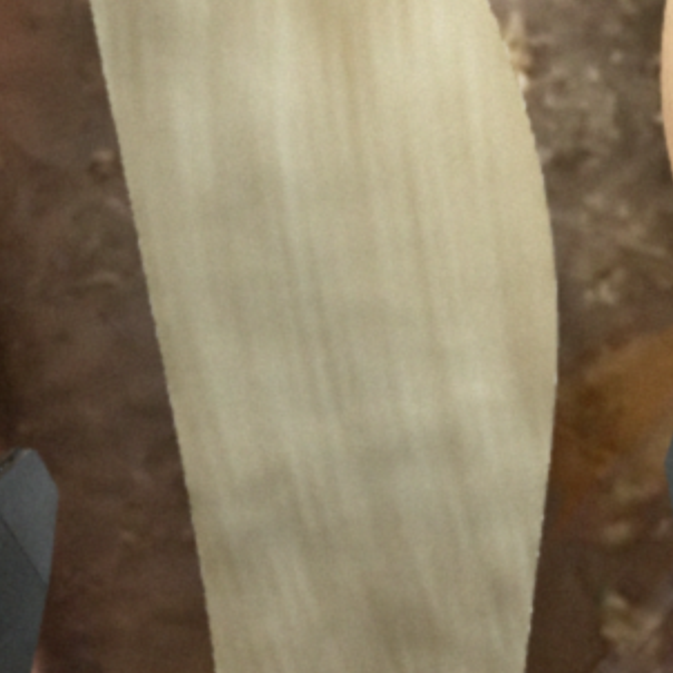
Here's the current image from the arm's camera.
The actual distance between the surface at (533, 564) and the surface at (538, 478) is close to 17 millimetres.
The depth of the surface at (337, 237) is 171 millimetres.
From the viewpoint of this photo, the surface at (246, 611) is 188 millimetres away.
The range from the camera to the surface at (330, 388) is 175 millimetres.
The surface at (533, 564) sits 186 millimetres from the camera.
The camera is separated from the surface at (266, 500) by 181 millimetres.
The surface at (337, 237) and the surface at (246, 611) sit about 66 millimetres from each other.
